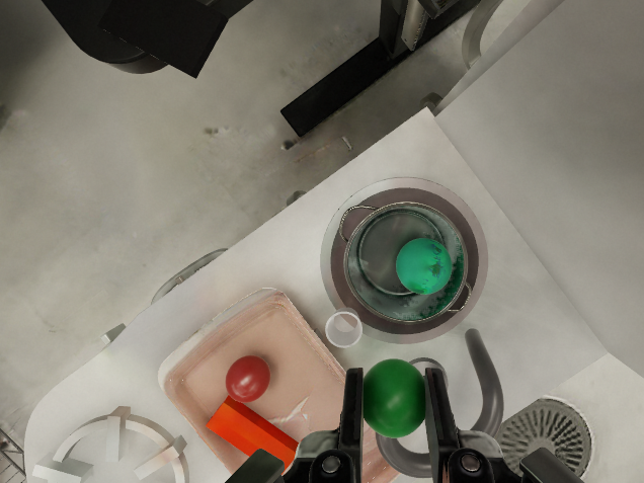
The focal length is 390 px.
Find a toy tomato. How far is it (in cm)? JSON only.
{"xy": [248, 380], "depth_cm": 34.0}
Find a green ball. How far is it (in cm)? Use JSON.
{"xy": [416, 268], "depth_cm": 37.7}
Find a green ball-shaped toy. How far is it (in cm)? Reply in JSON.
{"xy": [396, 401], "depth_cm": 14.0}
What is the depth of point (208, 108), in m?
0.863
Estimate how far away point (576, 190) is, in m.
0.216
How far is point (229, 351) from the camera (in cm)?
37.6
